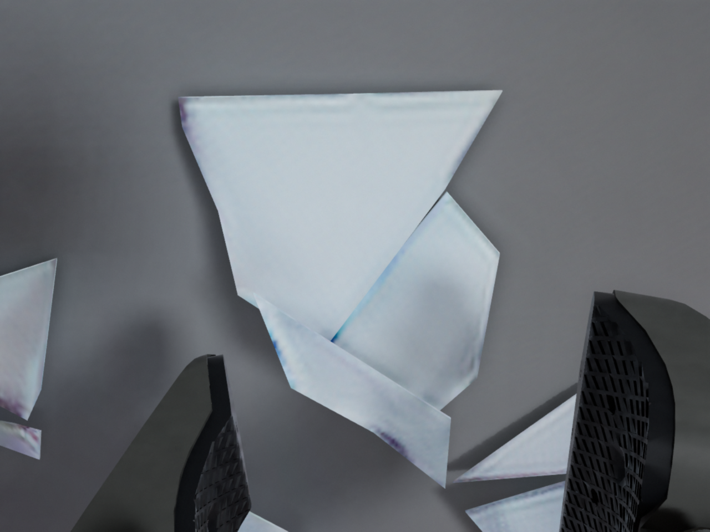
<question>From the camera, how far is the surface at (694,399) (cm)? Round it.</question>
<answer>8 centimetres</answer>
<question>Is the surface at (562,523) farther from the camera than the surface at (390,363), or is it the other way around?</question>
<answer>the surface at (390,363)</answer>
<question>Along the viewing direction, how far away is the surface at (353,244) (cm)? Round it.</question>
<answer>15 centimetres</answer>
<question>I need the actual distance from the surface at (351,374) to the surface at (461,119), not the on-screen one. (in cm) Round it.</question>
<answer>5 centimetres</answer>
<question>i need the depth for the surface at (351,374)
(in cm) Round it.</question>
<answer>14 centimetres</answer>
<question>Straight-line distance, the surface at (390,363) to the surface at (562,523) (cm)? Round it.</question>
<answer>4 centimetres</answer>
